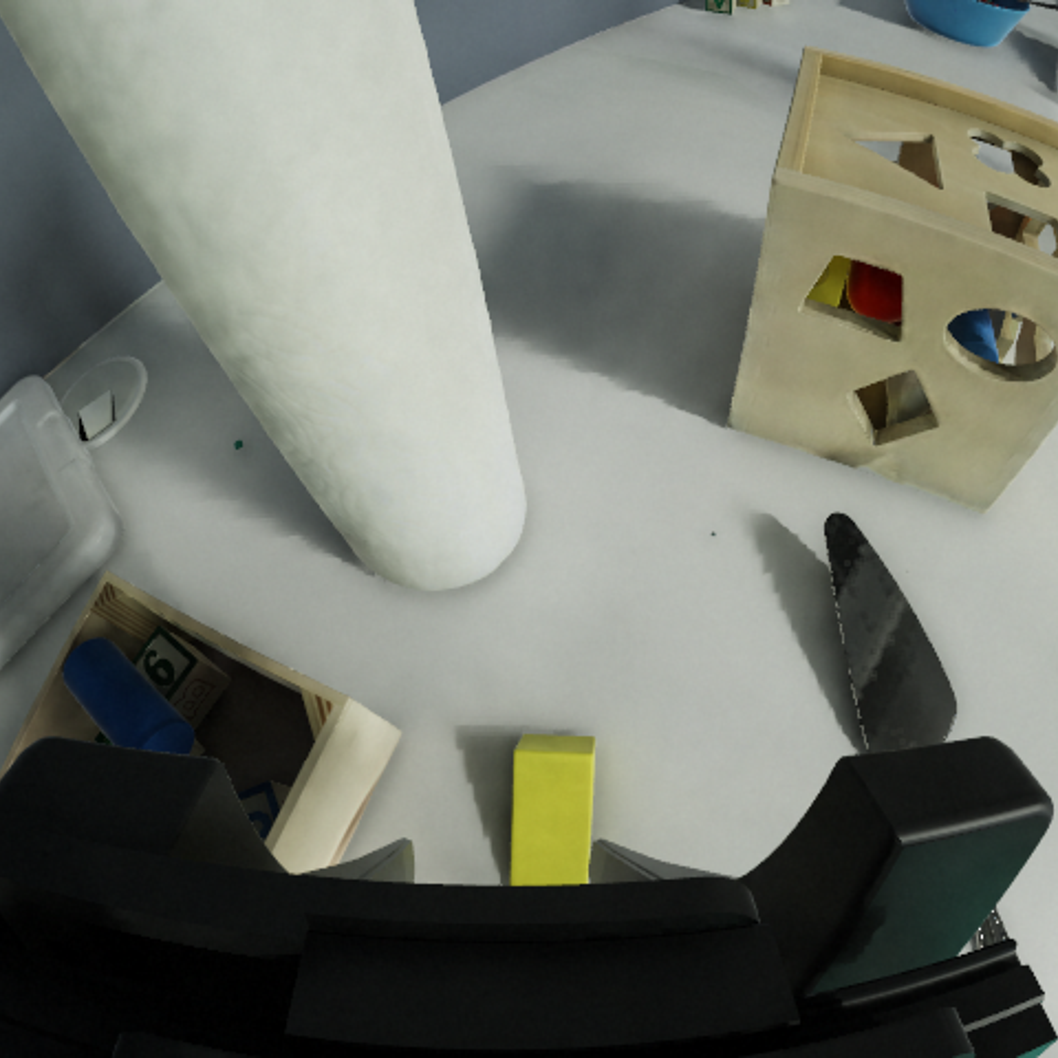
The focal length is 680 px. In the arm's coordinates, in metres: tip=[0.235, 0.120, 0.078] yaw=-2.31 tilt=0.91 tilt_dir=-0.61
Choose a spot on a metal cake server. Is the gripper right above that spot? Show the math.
Metal cake server: pixel (884, 668)
Where the gripper would land: (538, 857)
Error right in the image ≈ 0.142 m
Error up in the image ≈ 0.062 m
Image right, in the arm's axes = (cos(yaw), sin(yaw)) = (cos(-2.31), sin(-2.31)) = (-0.674, -0.739)
Image up, in the arm's axes = (-sin(yaw), cos(yaw)) = (0.739, -0.674)
Move = error right × image right + error up × image up = 0.142 × (-0.674, -0.739) + 0.062 × (0.739, -0.674) = (-0.050, -0.147) m
New position = tip + move = (0.235, 0.120) + (-0.050, -0.147) = (0.185, -0.027) m
Length of the move = √((-0.050)² + (-0.147)²) = 0.155 m
Lined up (within 0.02 m)? 0.155 ≥ 0.02, so no
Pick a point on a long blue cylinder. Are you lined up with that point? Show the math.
Long blue cylinder: pixel (89, 668)
Where the gripper would land: (538, 857)
Error right in the image ≈ -0.172 m
Error up in the image ≈ 0.058 m
Image right, in the arm's axes = (cos(yaw), sin(yaw)) = (cos(-2.31), sin(-2.31)) = (-0.674, -0.739)
Image up, in the arm's axes = (-sin(yaw), cos(yaw)) = (0.739, -0.674)
Move = error right × image right + error up × image up = -0.172 × (-0.674, -0.739) + 0.058 × (0.739, -0.674) = (0.159, 0.088) m
New position = tip + move = (0.235, 0.120) + (0.159, 0.088) = (0.394, 0.208) m
Length of the move = √(0.159² + 0.088²) = 0.182 m
Lined up (within 0.02 m)? 0.182 ≥ 0.02, so no
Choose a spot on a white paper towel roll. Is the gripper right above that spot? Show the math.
White paper towel roll: pixel (322, 150)
Where the gripper would land: (538, 857)
Error right in the image ≈ -0.023 m
Error up in the image ≈ 0.123 m
Image right, in the arm's axes = (cos(yaw), sin(yaw)) = (cos(-2.31), sin(-2.31)) = (-0.674, -0.739)
Image up, in the arm's axes = (-sin(yaw), cos(yaw)) = (0.739, -0.674)
Move = error right × image right + error up × image up = -0.023 × (-0.674, -0.739) + 0.123 × (0.739, -0.674) = (0.106, -0.066) m
New position = tip + move = (0.235, 0.120) + (0.106, -0.066) = (0.341, 0.054) m
Length of the move = √(0.106² + (-0.066)²) = 0.125 m
Lined up (within 0.02 m)? 0.125 ≥ 0.02, so no
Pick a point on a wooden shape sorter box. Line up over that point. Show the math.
Wooden shape sorter box: pixel (829, 203)
Where the gripper would land: (538, 857)
Error right in the image ≈ 0.114 m
Error up in the image ≈ 0.182 m
Image right, in the arm's axes = (cos(yaw), sin(yaw)) = (cos(-2.31), sin(-2.31)) = (-0.674, -0.739)
Image up, in the arm's axes = (-sin(yaw), cos(yaw)) = (0.739, -0.674)
Move = error right × image right + error up × image up = 0.114 × (-0.674, -0.739) + 0.182 × (0.739, -0.674) = (0.058, -0.207) m
New position = tip + move = (0.235, 0.120) + (0.058, -0.207) = (0.293, -0.087) m
Length of the move = √(0.058² + (-0.207)²) = 0.215 m
Lined up before the move (within 0.02 m)? 0.215 ≥ 0.02, so no
